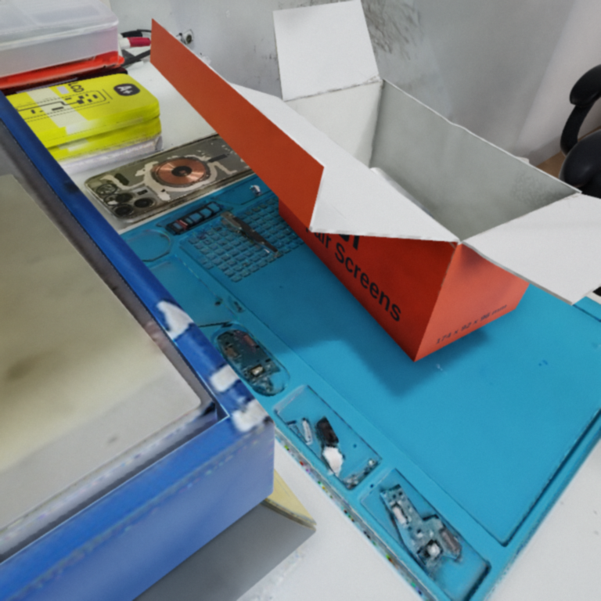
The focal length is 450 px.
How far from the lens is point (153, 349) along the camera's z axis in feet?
0.343

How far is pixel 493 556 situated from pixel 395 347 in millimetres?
122

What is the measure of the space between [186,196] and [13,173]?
23.0cm

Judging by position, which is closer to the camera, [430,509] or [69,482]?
[69,482]

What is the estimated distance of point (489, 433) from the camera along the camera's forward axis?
0.247 metres

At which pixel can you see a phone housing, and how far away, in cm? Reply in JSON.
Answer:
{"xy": [160, 182], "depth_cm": 39.7}

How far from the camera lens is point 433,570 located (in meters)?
0.200

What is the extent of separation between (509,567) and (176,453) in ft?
0.617

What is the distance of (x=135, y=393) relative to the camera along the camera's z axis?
0.096 meters

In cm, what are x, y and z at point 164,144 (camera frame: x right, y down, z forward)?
(-13.9, -16.0, 45.8)

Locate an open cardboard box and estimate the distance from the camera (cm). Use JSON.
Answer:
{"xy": [374, 248], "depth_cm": 27.1}

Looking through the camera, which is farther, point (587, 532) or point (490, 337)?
point (490, 337)

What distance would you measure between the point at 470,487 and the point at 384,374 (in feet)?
0.249

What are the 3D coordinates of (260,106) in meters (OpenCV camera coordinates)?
(-0.023, -0.115, 0.265)

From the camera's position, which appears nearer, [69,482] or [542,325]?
[69,482]

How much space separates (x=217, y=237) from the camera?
0.355 meters

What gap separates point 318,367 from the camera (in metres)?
0.273

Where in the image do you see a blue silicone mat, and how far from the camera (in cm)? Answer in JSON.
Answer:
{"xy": [468, 435], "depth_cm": 24.6}

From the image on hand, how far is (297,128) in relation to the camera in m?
0.256

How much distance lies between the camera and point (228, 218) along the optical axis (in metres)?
0.368

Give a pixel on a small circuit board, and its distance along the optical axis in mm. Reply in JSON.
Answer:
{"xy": [435, 544], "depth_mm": 204}
